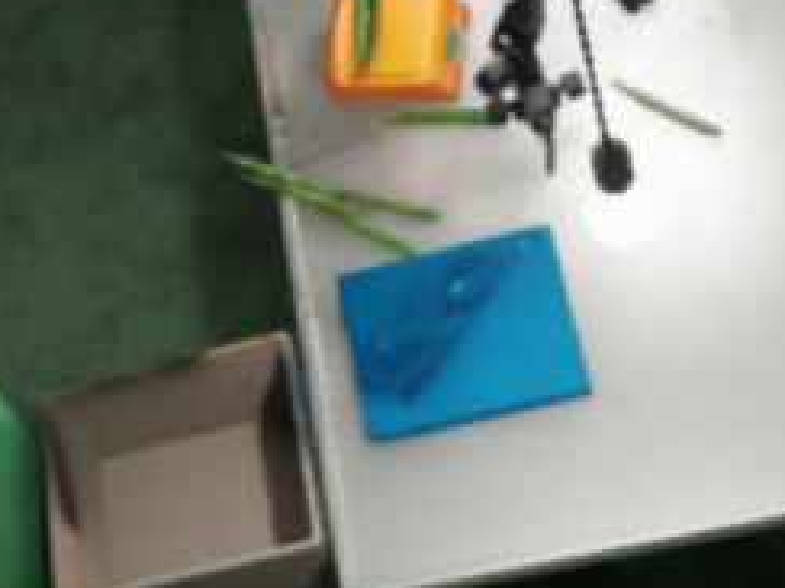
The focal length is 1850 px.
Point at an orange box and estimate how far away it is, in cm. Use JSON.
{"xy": [435, 75], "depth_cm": 353.0}
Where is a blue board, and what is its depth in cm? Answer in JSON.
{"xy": [439, 348], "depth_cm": 333.5}
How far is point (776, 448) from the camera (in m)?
3.116
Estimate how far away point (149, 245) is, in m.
4.663
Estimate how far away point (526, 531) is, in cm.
316.8
